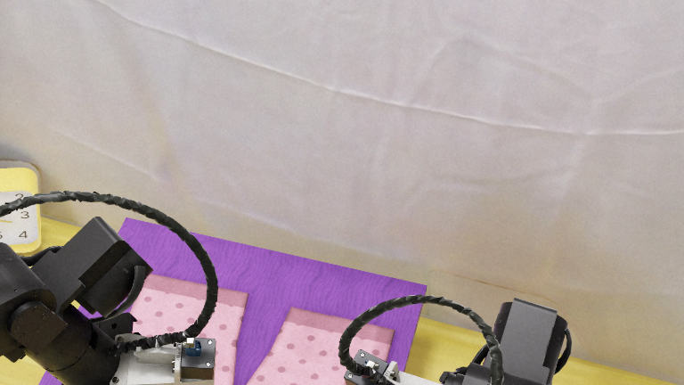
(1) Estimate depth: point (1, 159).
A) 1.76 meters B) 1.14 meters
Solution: A)
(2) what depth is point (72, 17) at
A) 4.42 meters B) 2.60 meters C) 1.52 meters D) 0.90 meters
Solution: C)
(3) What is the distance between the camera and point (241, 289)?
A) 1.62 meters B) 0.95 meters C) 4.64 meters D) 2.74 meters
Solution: A)
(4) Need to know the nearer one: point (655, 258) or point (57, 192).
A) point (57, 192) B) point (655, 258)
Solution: A)
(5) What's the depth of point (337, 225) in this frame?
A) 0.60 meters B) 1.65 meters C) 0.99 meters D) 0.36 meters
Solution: B)
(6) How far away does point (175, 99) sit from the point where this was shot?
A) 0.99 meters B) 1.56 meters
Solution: B)
